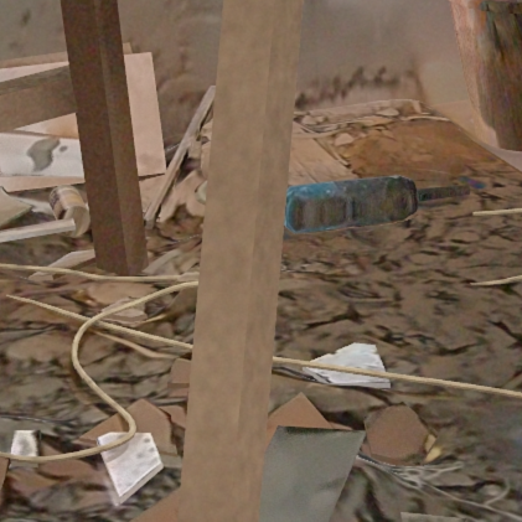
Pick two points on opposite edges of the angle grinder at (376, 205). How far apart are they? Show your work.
Real size ≈ 5.5 cm
Edges: (373, 177), (378, 223)
Size in pixels = sqrt((378 - 373)^2 + (223 - 177)^2) = 46 px
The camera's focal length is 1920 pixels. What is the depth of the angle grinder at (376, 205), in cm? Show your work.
Depth = focal length * real size / size in pixels = 1920 * 5.5 / 46 = 229.6 cm
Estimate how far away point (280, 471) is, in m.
1.690
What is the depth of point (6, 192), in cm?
243.3
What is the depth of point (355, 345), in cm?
203.7
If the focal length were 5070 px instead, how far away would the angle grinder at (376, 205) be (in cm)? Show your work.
Depth = focal length * real size / size in pixels = 5070 * 5.5 / 46 = 606.2 cm
